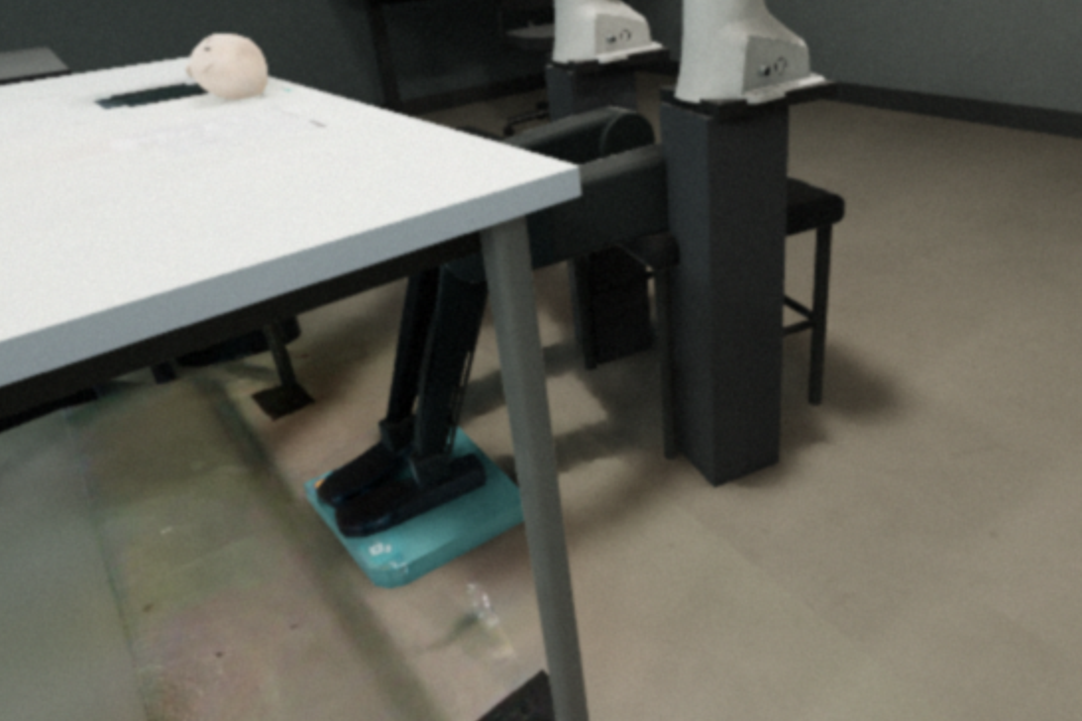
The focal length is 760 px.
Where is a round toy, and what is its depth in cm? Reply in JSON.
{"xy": [232, 66], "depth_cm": 98.0}
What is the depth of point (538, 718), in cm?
99.2
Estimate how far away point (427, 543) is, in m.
1.239
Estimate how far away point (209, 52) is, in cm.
97.3
